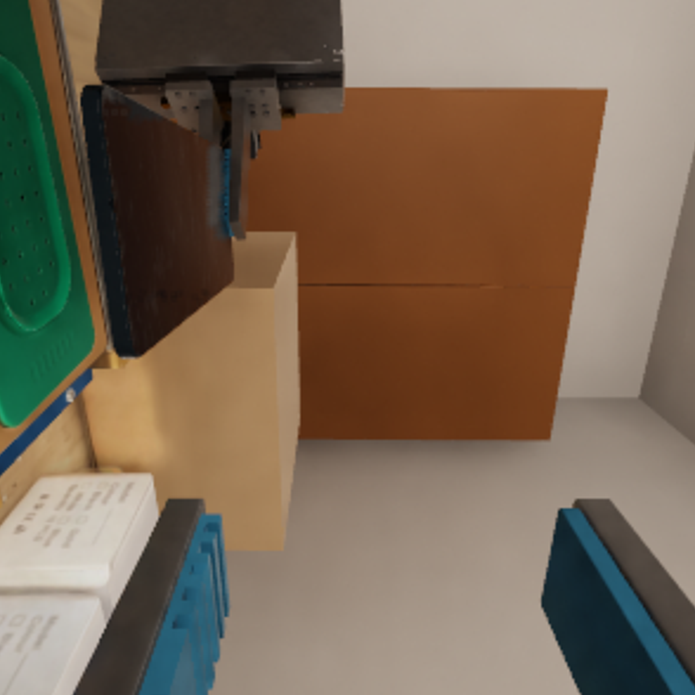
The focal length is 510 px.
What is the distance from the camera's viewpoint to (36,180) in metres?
0.213

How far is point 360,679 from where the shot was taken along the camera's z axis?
119.7 cm

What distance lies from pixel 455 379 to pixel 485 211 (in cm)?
58.6

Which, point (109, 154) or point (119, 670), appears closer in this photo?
point (119, 670)

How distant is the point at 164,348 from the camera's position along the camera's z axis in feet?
1.550

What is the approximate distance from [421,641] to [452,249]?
1104 millimetres

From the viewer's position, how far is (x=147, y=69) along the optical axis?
282mm

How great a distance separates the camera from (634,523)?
1693 mm

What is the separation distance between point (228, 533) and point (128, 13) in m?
0.481

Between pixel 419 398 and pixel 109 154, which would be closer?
pixel 109 154

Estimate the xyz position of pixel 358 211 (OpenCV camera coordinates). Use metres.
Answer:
(0.030, -0.436, 1.591)

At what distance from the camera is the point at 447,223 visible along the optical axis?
161.3 centimetres

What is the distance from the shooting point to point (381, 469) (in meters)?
1.931

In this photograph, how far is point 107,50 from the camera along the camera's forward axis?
0.283m

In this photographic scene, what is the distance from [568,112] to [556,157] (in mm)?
128

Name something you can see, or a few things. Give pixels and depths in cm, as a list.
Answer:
- black phone [180,180]: 19.1 cm

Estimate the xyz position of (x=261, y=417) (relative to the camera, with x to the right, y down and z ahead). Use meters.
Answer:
(-0.086, 0.066, 0.504)

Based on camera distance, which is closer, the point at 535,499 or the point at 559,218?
the point at 559,218
